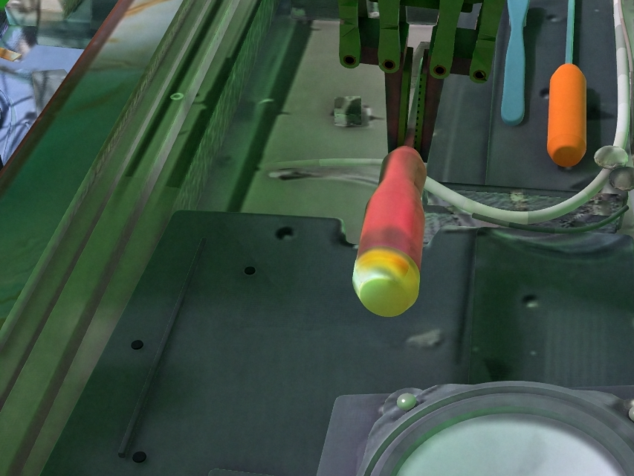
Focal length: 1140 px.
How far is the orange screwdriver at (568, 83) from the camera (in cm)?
72.8
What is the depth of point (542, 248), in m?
0.605
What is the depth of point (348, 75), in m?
0.817
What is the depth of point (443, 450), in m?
0.425
